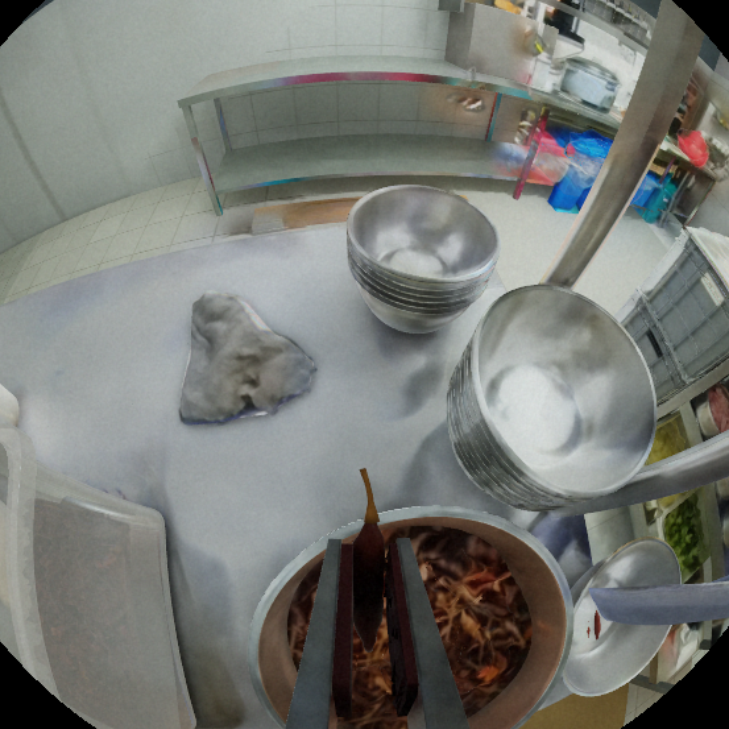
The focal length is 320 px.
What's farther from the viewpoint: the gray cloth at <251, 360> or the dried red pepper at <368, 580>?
The gray cloth is further.
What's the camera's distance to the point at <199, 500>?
The depth is 280 mm.
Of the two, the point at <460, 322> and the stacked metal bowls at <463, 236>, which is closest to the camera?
the stacked metal bowls at <463, 236>
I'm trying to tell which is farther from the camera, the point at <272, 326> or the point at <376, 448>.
The more distant is the point at <272, 326>.
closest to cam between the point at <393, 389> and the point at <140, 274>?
Looks like the point at <393, 389>.
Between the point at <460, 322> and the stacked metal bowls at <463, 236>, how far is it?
Best guess: 107 mm.
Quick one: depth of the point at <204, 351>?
It's 342 mm away.
